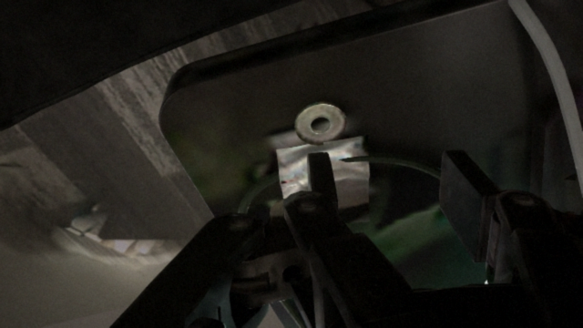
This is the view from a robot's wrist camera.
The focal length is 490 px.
Q: is the washer seen at (x=336, y=126) more distant from the lens than the spot at pixel (x=214, y=283)
A: yes
Q: the spot at pixel (x=209, y=232) or the spot at pixel (x=233, y=177) nearer to camera
A: the spot at pixel (x=209, y=232)
Q: Between the spot at pixel (x=228, y=22) and the spot at pixel (x=526, y=203), which is further from where the shot was taken?
A: the spot at pixel (x=228, y=22)
